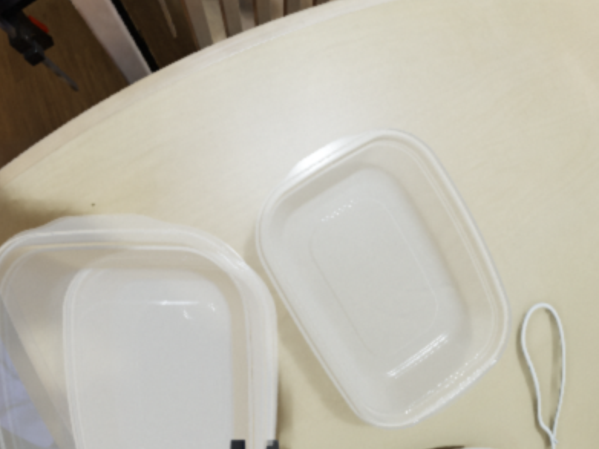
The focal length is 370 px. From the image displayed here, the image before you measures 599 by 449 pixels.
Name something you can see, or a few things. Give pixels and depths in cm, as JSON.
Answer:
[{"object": "plastic container", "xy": [408, 232], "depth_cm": 30.4}]

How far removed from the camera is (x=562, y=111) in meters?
0.348

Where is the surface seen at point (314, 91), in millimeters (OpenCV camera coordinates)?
(15, -115, 310)

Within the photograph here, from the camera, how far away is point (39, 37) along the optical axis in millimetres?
418

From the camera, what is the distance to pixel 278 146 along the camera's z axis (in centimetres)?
30.3

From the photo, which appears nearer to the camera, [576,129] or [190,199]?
[190,199]

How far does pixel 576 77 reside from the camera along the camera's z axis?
357 mm

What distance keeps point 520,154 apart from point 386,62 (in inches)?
6.30

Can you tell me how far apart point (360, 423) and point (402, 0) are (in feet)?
1.334

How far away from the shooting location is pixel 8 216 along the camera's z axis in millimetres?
269

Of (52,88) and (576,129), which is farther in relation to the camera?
(52,88)

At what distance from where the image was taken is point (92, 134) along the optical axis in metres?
0.285

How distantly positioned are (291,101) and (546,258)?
0.960 feet

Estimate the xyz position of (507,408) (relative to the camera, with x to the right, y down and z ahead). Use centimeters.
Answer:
(22.4, 17.9, 31.5)

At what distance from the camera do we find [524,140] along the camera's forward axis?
33.6 centimetres

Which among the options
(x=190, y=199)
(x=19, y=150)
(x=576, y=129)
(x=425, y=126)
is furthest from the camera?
(x=19, y=150)

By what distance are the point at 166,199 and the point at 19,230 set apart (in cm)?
14.6

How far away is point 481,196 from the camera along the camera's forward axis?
323 millimetres
